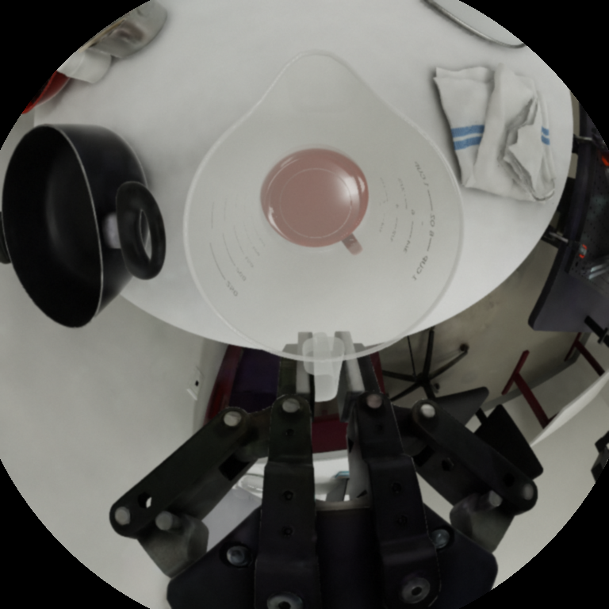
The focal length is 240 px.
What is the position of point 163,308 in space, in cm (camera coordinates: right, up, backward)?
(-20.5, -0.5, -30.1)

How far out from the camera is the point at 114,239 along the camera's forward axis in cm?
14.4

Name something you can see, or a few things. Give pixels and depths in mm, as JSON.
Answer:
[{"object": "clear plastic measuring jug", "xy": [295, 234], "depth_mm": 143}, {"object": "white tea towel", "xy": [485, 142], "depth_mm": 164}, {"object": "swivel chair", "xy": [465, 404], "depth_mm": 931}, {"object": "black cooking pot", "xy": [54, 242], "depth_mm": 212}]

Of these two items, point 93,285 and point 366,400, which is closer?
point 366,400

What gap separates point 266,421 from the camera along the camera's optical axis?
0.229 feet

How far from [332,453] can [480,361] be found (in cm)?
158.1

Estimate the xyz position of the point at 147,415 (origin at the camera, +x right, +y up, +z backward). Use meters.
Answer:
(-0.467, -0.328, -0.535)

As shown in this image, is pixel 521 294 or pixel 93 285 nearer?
pixel 93 285

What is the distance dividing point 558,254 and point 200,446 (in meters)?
0.54

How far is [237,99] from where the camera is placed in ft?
0.55

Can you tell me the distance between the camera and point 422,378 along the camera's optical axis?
51.86 inches

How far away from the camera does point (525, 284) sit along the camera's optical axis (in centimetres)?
110.6

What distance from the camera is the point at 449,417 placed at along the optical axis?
6.1 cm

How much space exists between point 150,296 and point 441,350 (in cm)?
161.7

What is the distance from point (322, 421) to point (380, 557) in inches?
30.78

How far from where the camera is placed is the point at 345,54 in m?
0.14

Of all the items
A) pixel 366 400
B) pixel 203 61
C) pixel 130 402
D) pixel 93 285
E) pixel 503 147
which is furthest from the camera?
pixel 130 402

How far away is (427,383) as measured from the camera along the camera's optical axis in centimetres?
128.3
